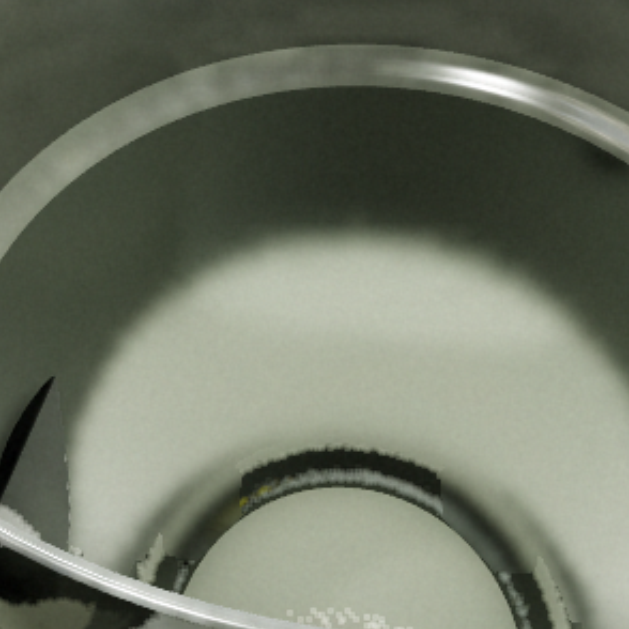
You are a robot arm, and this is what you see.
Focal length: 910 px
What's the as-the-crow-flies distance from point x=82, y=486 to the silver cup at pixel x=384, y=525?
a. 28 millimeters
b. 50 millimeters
b

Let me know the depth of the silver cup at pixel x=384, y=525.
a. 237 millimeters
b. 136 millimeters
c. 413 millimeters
b

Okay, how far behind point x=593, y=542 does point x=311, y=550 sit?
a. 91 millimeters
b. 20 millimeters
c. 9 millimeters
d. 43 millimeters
b

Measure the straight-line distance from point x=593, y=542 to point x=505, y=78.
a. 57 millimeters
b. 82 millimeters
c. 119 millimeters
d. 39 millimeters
a

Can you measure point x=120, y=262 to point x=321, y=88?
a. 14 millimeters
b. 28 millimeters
b

